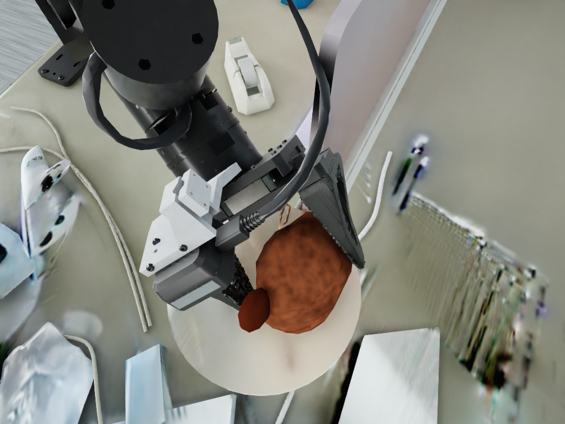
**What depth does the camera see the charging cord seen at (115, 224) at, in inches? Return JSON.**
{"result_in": 22.1}

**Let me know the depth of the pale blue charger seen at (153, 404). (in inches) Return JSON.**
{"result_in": 16.9}

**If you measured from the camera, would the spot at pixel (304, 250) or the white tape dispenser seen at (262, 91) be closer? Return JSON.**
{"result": "spot at pixel (304, 250)"}

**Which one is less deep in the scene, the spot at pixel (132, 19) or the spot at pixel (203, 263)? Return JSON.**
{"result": "spot at pixel (132, 19)"}

